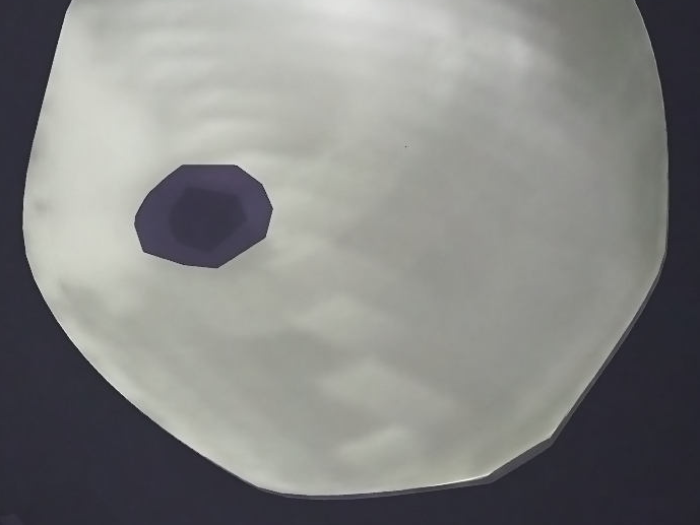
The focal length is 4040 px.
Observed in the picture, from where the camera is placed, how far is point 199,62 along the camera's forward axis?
44.9 centimetres

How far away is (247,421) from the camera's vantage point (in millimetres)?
416

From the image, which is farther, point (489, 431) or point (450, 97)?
point (450, 97)

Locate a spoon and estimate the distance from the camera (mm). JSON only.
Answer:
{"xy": [323, 21], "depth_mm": 448}

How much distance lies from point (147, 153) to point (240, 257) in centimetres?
1.8

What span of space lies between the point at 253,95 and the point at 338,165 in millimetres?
14

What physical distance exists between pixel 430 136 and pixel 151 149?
0.031m

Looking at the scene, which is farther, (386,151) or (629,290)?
(386,151)

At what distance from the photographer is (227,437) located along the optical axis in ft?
1.356

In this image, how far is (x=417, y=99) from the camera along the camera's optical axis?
44.1 cm

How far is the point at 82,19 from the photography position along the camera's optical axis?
45.1 cm

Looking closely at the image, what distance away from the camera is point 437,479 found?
40.2 centimetres

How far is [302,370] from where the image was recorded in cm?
42.1

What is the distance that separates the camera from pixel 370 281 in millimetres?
428

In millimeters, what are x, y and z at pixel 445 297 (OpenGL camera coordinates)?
(10, -4, -423)

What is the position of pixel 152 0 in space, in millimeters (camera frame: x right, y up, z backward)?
(-22, 29, -453)

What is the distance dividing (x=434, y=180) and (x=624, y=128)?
0.079 feet
